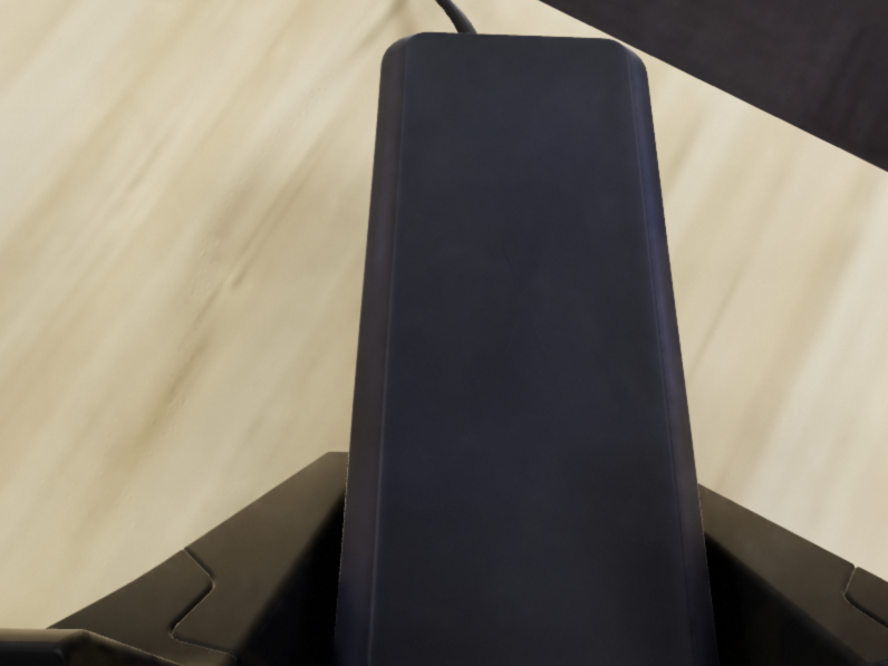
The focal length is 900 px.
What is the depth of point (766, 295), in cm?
16.8
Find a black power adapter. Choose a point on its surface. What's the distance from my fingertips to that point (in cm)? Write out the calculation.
Where the fingertips would meet: at (471, 496), depth: about 11.2 cm
Black power adapter: at (537, 190), depth: about 8.8 cm
Ahead = object depth - fingertip depth = 8.8 - 11.2 = -2.4 cm
Right of the fingertips: about 0.5 cm
Down from the fingertips: about -3.4 cm
Distance = sqrt(ahead^2 + right^2 + down^2) = sqrt((-2.4)^2 + 0.5^2 + (-3.4)^2) = 4.2 cm
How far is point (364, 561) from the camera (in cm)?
7.1
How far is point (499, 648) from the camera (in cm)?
6.7
